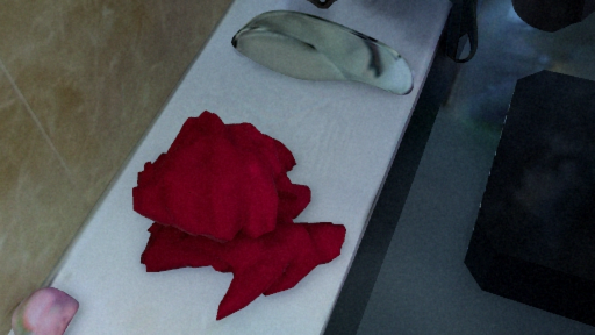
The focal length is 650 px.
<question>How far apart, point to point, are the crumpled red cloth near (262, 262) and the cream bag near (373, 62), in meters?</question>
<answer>0.43m</answer>
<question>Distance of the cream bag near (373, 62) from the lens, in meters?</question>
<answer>1.11m</answer>
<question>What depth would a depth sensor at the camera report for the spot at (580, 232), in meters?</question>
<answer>1.50m</answer>
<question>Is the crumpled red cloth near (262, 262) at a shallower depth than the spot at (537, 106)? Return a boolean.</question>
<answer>true</answer>
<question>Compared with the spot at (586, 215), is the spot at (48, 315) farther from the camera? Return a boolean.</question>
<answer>false</answer>
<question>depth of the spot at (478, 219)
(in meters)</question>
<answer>1.54m</answer>
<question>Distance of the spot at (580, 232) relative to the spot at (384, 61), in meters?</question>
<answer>0.72m</answer>
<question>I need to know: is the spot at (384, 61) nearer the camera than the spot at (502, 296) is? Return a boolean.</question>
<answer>true</answer>
